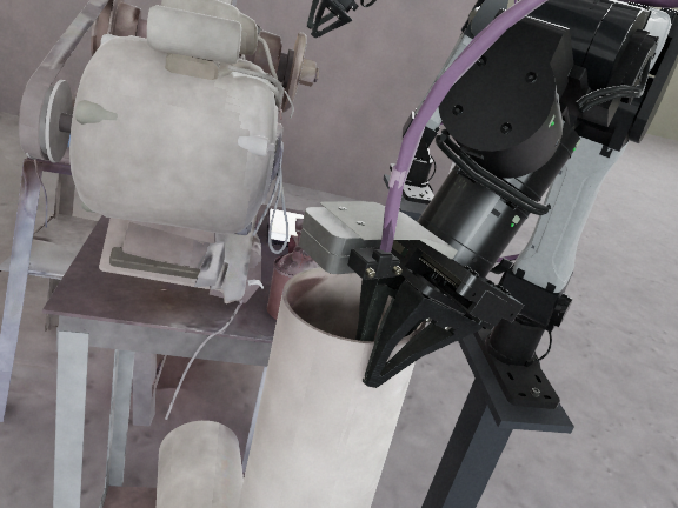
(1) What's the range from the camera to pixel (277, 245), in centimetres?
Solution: 106.9 centimeters
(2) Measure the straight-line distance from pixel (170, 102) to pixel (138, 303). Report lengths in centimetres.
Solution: 31.0 centimeters
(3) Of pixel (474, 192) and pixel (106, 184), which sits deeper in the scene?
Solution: pixel (106, 184)
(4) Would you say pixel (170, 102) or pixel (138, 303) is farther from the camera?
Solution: pixel (138, 303)
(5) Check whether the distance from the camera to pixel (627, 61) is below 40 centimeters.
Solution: yes
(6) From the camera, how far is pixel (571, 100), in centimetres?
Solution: 35.7 centimeters
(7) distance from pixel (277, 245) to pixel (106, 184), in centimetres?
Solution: 49.4 centimeters
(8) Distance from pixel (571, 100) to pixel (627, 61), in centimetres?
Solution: 3.7 centimeters
